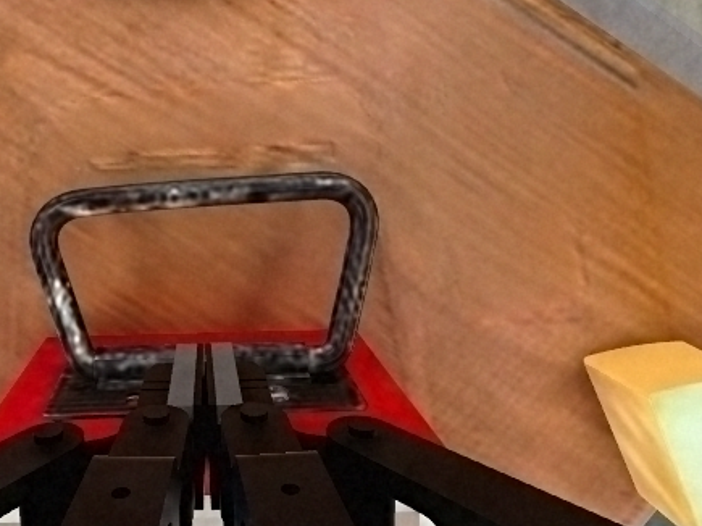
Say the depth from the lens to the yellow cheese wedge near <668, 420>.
231 millimeters
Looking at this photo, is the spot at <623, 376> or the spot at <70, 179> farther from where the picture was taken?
the spot at <623, 376>
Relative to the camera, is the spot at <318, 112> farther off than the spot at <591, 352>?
no
